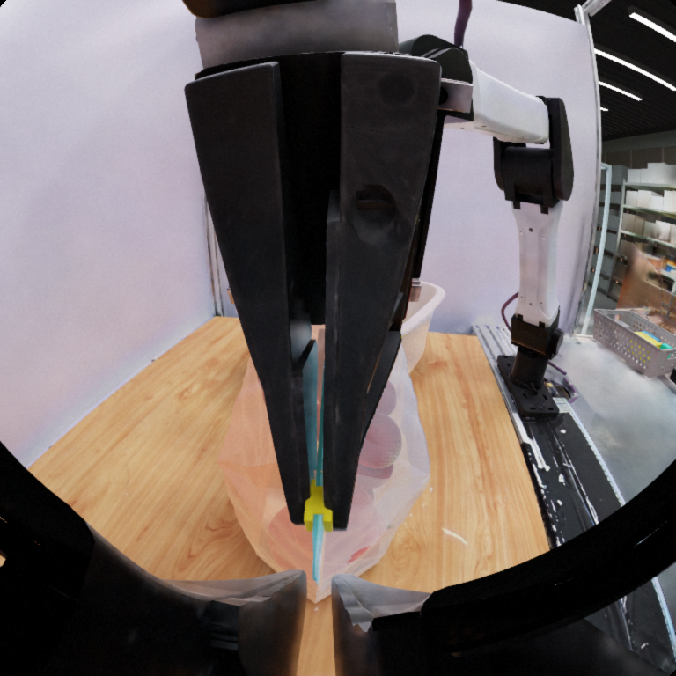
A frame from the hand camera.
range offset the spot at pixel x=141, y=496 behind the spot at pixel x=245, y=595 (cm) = 29
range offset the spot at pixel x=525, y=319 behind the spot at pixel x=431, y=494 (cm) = 10
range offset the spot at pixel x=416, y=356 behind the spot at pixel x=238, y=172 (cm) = 51
